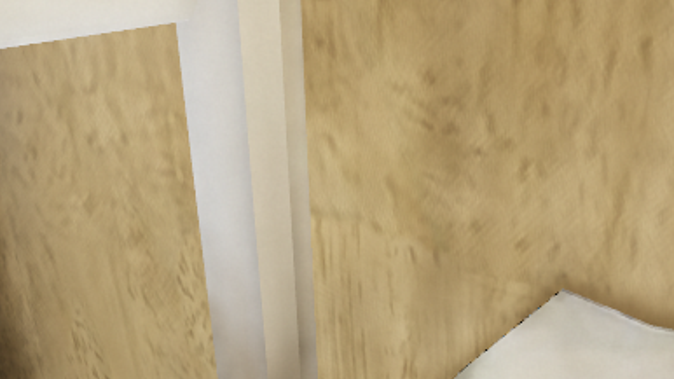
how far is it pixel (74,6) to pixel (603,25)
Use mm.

118 mm

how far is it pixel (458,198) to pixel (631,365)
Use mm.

56 mm

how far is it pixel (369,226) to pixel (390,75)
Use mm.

40 mm

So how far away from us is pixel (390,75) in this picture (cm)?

19.7 cm

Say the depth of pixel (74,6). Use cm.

8.5 cm

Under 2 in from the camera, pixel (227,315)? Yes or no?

No

